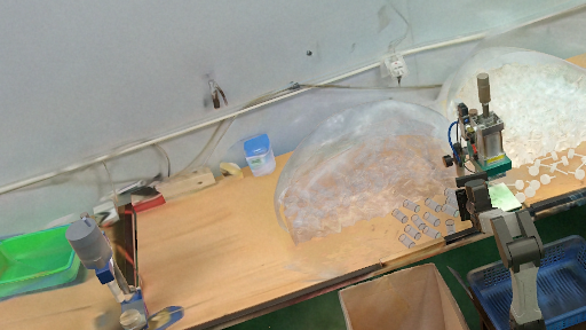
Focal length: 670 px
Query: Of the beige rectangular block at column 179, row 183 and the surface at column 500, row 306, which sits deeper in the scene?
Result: beige rectangular block at column 179, row 183
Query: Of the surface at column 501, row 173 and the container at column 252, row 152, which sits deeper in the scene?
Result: container at column 252, row 152
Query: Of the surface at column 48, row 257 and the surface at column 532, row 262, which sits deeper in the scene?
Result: surface at column 48, row 257
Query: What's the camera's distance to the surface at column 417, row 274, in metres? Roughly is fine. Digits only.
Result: 2.2
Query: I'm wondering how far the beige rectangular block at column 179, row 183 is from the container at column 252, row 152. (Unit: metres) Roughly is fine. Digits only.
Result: 0.3
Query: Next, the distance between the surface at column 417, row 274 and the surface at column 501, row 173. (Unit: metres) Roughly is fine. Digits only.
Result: 0.4
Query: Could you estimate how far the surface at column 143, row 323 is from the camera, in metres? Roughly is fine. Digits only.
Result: 2.2
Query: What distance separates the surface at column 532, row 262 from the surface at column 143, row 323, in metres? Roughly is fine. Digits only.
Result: 1.2
